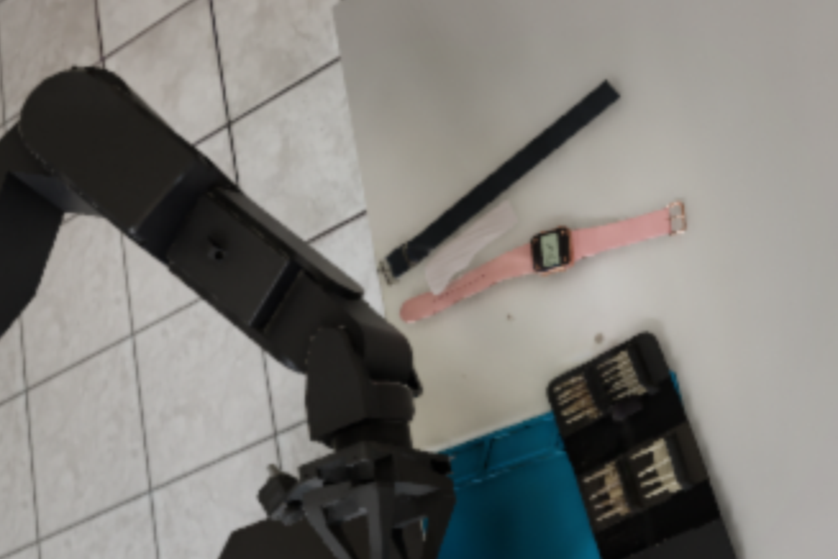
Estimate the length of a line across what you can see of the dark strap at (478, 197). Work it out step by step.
Physical size ~ 25.7 cm
Endpoints: (389, 269), (614, 89)
Size in pixels = sqrt((614 - 389)**2 + (269 - 89)**2) = 288 px
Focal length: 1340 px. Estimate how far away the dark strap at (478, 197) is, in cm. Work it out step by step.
Depth = focal length * physical size / size in pixels = 1340 * 25.7 / 288 = 119.6 cm
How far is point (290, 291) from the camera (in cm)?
101.1
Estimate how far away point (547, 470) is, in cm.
105.1
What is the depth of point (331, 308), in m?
0.982
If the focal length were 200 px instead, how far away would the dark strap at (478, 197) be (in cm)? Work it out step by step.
Depth = focal length * physical size / size in pixels = 200 * 25.7 / 288 = 17.8 cm
